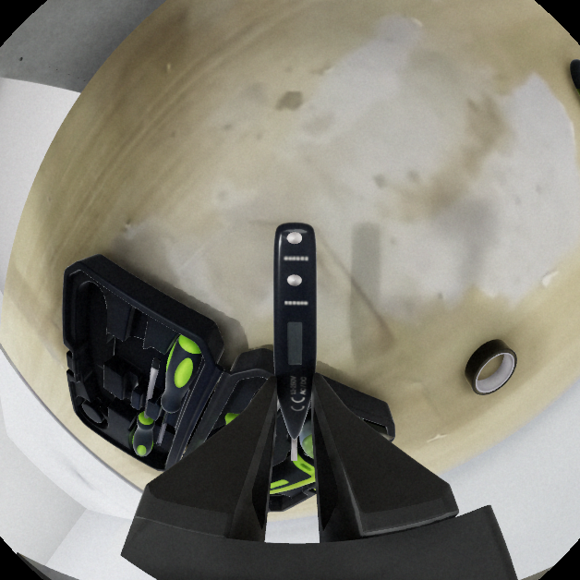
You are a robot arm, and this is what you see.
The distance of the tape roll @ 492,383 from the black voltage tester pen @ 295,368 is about 8.3 in.
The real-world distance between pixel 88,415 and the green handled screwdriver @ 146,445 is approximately 3.6 in.
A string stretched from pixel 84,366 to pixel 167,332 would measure 5.5 in.
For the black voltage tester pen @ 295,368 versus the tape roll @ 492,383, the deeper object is the tape roll.
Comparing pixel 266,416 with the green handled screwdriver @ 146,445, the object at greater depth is the green handled screwdriver @ 146,445.
